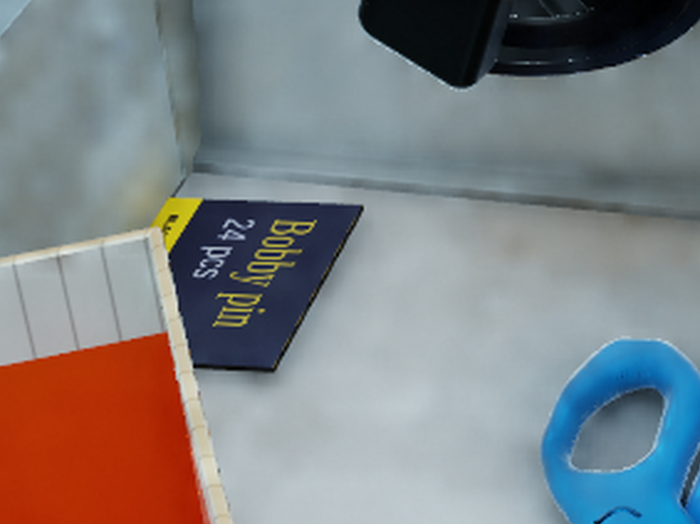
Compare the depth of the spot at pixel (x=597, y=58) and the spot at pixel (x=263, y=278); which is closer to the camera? the spot at pixel (x=597, y=58)
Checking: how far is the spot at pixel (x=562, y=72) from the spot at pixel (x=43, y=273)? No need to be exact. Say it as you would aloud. nine centimetres
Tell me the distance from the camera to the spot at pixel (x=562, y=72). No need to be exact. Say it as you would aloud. forty centimetres
